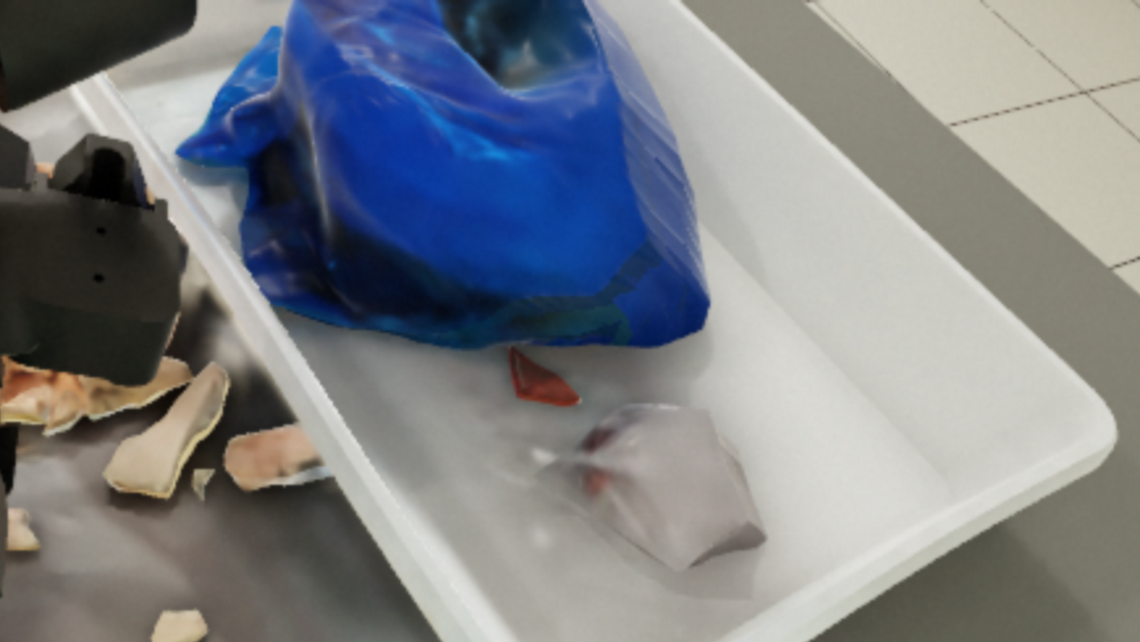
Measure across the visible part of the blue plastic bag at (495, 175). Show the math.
Real size ≈ 21.5 cm
Opposite edges: (249, 175), (685, 175)
Size in the image = 685 − 249 = 436 px
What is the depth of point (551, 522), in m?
0.516
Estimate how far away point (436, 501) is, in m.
0.511
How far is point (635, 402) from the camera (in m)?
0.566
